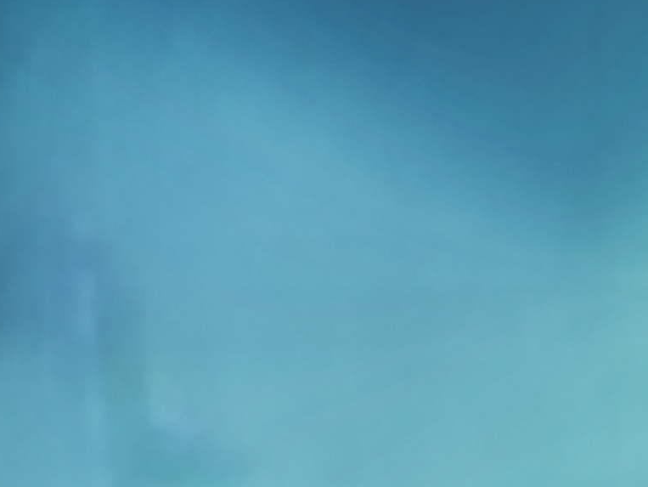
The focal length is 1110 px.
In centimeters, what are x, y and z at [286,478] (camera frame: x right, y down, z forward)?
(-3.0, 18.9, 89.1)

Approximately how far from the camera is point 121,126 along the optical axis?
0.87 m

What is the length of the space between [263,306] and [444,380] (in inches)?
6.16

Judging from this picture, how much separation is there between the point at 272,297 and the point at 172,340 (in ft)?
0.28

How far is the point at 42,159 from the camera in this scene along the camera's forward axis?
2.847 feet

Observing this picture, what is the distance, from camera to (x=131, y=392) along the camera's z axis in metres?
0.88

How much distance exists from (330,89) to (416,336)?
0.677 feet

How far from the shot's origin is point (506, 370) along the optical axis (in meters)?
0.89

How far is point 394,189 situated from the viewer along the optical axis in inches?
34.53

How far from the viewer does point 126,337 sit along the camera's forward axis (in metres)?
0.88

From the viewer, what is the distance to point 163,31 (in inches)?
34.00

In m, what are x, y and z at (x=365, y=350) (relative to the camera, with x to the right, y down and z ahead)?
(0.033, 0.085, 0.885)

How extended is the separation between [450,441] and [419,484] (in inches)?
1.70

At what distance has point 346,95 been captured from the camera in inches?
34.28

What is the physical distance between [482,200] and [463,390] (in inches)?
6.02

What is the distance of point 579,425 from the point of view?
0.90 m

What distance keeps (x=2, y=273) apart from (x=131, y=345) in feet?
0.38

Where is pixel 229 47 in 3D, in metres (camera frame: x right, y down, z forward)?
(-0.073, -0.152, 0.866)
